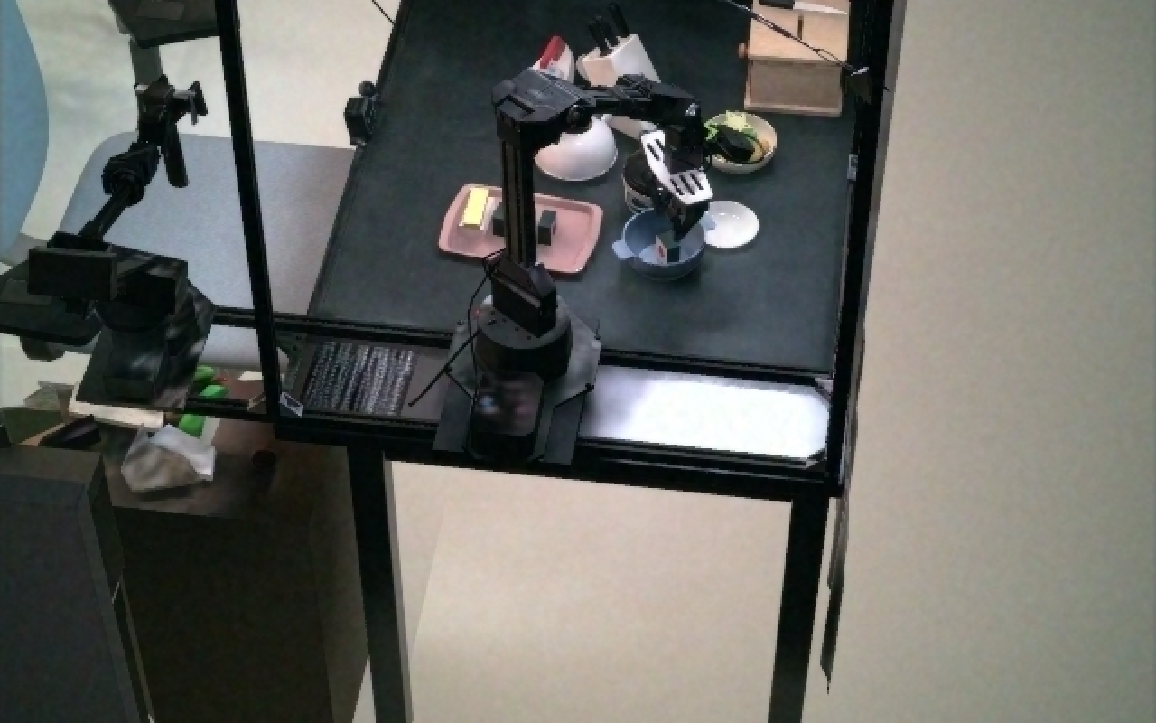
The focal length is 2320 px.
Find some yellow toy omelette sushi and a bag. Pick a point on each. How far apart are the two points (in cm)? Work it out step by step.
Yellow toy omelette sushi: at (479, 219), depth ≈ 334.6 cm
Bag: at (138, 472), depth ≈ 322.8 cm
Offset in the image plane ≈ 59.1 cm
Depth offset = 334.6 − 322.8 = 11.8 cm
Straight-line distance = √(offset in the image plane² + depth offset²) = √(59.1² + 11.8²) = 60.3 cm
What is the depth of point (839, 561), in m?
3.165
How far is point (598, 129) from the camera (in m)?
3.434
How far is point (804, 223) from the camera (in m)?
3.393
